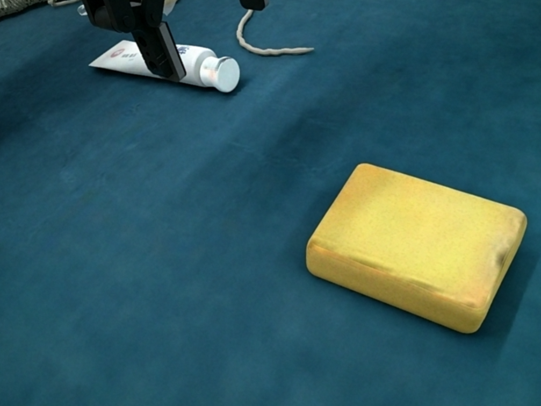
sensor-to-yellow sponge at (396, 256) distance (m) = 0.23
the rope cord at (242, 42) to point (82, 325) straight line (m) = 0.31
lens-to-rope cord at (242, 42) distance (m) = 0.47
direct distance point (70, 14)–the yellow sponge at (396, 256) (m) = 0.59
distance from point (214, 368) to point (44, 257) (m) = 0.16
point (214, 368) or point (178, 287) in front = point (214, 368)
